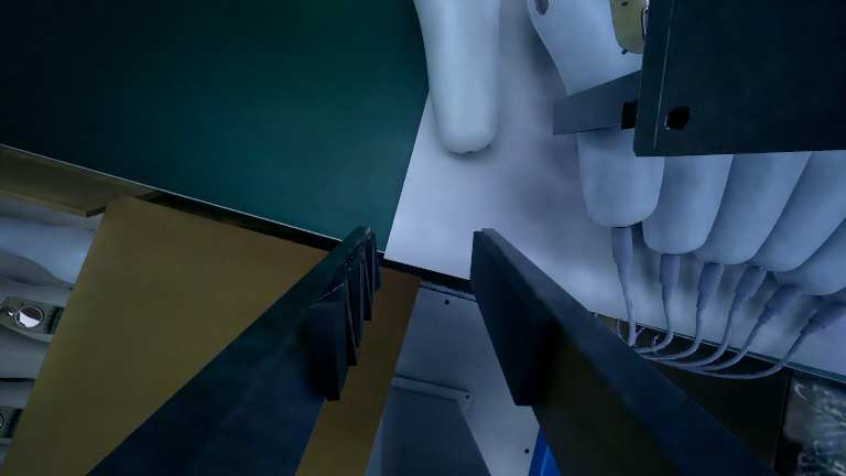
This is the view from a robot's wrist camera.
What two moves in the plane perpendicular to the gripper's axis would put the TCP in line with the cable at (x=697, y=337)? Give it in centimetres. right by 22.0 centimeters; down by 10.7 centimeters
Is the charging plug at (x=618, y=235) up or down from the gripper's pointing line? down
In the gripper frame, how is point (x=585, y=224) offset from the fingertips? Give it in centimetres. right by 12.9 centimeters; down by 2.0 centimeters; forward by 11.7 centimeters
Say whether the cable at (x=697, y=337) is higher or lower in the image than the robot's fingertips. lower
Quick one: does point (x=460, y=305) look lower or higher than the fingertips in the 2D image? lower
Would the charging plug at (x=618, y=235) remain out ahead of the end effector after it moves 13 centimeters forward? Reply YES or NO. NO
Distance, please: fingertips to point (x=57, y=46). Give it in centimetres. approx. 27.5 centimeters
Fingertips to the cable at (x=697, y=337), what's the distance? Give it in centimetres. approx. 26.0 centimeters
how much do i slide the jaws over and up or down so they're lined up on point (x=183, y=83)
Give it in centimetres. left by 16.0 centimeters; up by 7.8 centimeters
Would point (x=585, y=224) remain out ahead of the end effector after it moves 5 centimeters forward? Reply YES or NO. YES
